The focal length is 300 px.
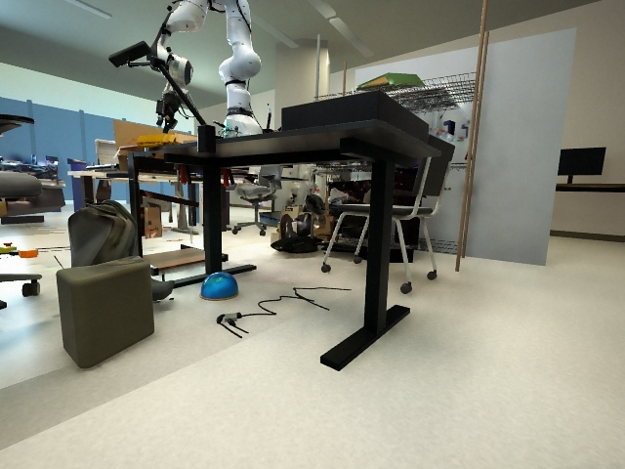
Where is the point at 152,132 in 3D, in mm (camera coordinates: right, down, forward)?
(-1034, -661, 1919)

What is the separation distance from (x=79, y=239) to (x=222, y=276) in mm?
570

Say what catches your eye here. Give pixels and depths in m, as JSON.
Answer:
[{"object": "yellow towel", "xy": [145, 140], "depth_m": 1.310}, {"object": "black bag", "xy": [285, 243], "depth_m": 2.350}, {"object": "side chair", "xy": [433, 170], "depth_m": 1.565}, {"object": "blue dome", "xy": [217, 284], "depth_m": 1.381}]

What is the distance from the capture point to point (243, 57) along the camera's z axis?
4.317 ft

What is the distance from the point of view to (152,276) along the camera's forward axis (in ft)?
5.657

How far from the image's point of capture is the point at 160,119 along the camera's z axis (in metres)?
1.314

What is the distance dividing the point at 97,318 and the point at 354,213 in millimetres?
1316

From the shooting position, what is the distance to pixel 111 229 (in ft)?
3.164

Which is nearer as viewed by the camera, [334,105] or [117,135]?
[334,105]

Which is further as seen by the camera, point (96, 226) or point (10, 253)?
point (10, 253)

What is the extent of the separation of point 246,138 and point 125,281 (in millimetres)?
593

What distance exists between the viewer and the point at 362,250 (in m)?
2.358

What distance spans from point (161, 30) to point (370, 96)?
106.6 centimetres

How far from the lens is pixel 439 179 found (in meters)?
1.675

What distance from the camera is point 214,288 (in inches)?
54.09

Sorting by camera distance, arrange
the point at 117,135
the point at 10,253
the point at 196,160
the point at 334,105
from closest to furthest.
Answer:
the point at 334,105
the point at 196,160
the point at 117,135
the point at 10,253

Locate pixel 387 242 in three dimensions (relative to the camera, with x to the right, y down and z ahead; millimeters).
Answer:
(263, 29, 1042)

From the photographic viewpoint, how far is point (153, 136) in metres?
1.323
